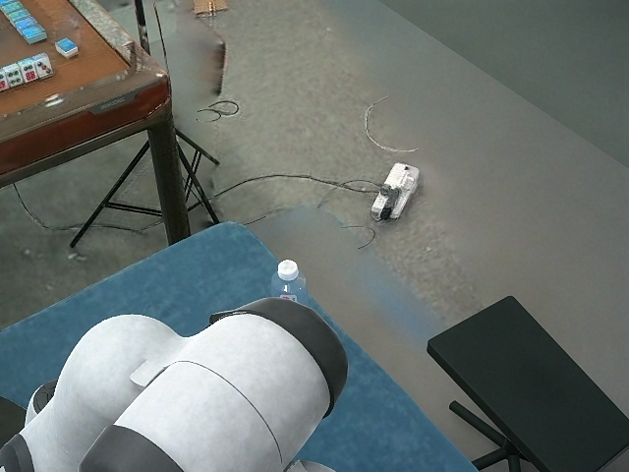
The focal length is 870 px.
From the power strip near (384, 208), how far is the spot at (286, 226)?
0.31 m.

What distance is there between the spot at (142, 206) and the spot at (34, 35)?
0.83 m.

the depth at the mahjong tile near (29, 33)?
2.09 m.

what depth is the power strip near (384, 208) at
2.75 m.

